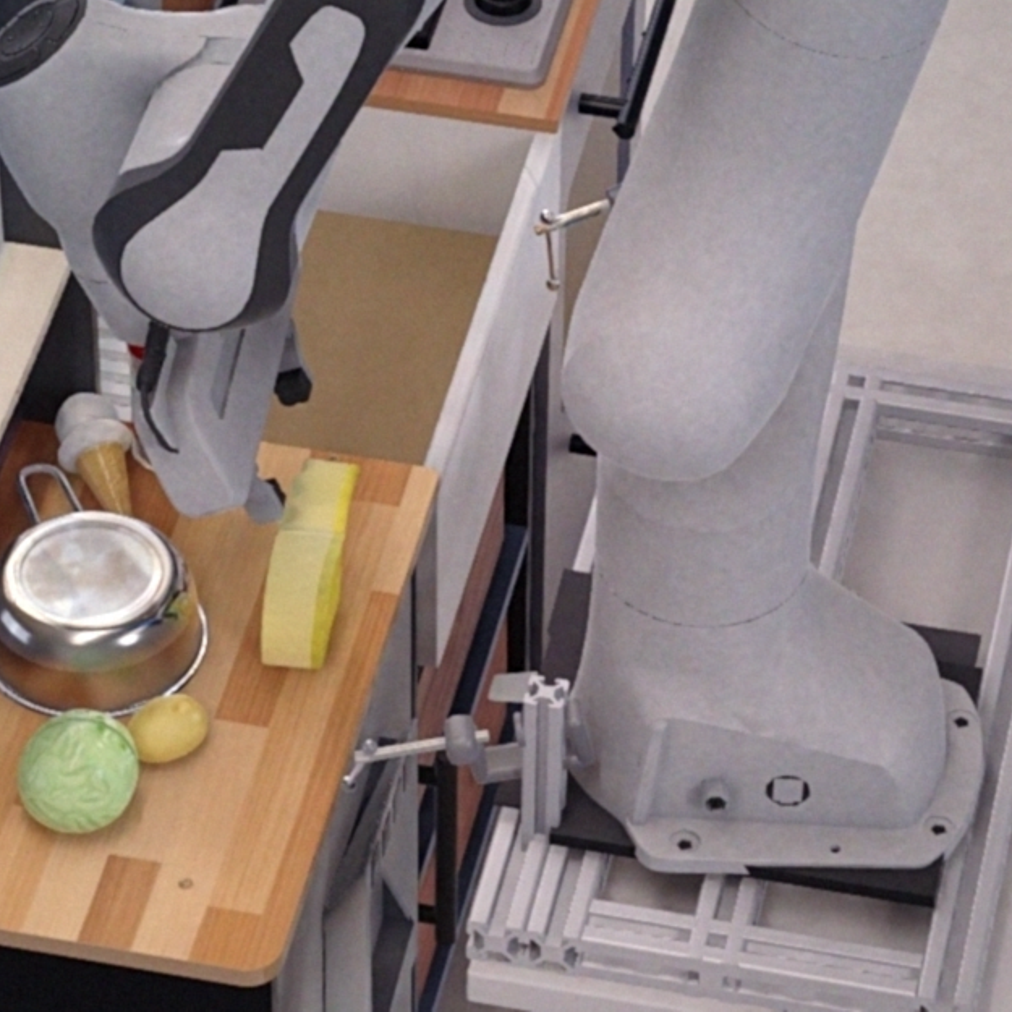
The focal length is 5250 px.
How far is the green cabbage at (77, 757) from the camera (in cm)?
273.2
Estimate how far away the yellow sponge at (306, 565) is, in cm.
296.4
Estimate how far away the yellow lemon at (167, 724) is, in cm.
279.4
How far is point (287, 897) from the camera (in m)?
2.73
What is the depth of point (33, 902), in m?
2.73
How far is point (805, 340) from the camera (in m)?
2.49
